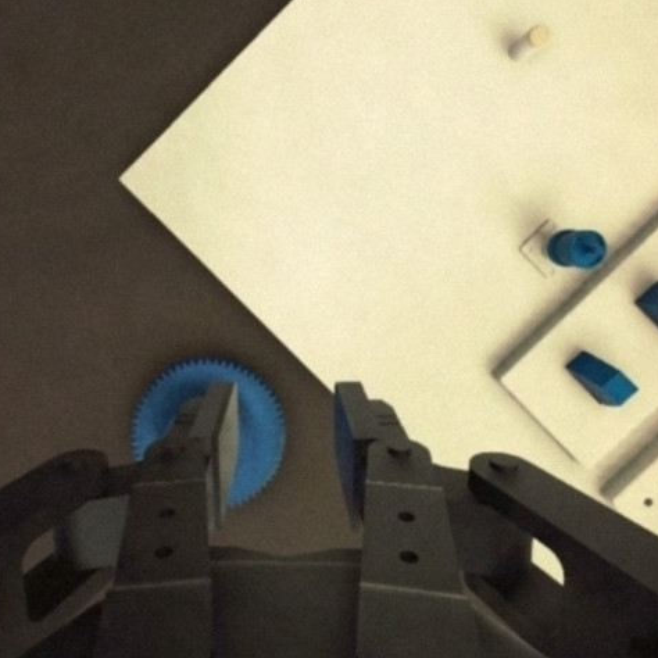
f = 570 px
The depth at the small blue block at x=585, y=367 is 9 inches.
The z-distance from the camera to point x=4, y=493 is 4 inches.
The z-distance from the camera to the small blue peg at x=587, y=256 is 8 inches.
